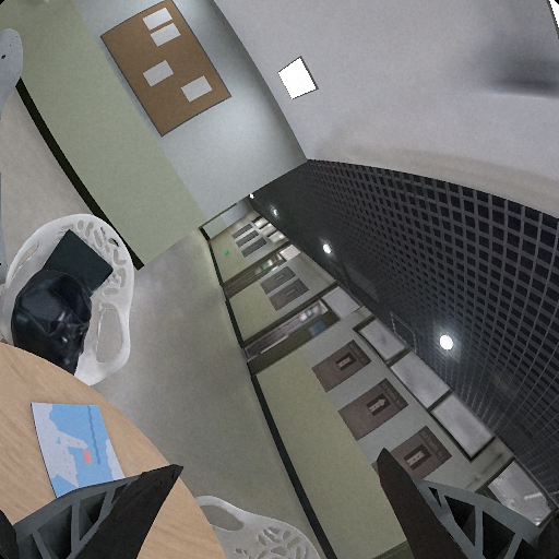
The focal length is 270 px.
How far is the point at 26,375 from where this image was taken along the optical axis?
36.7 centimetres

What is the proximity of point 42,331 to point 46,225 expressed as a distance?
46.3 centimetres

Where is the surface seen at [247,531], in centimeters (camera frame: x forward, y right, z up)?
(84.7, -14.7, -114.7)

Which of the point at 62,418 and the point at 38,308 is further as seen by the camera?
the point at 38,308

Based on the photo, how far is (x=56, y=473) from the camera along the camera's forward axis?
28.7cm

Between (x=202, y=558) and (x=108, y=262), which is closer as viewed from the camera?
(x=202, y=558)

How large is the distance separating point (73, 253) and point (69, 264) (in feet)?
0.175

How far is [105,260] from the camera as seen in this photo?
1.094 meters

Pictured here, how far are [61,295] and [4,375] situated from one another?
23.78 inches

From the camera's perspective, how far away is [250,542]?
0.816 metres

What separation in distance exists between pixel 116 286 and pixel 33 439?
94.7 centimetres

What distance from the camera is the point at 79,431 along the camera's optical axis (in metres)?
0.414

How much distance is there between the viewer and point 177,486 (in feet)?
1.885

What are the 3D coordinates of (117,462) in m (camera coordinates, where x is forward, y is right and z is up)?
(0.452, -0.381, -0.430)

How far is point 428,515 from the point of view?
4.5cm

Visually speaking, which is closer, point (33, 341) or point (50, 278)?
point (33, 341)

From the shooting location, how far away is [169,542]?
385mm
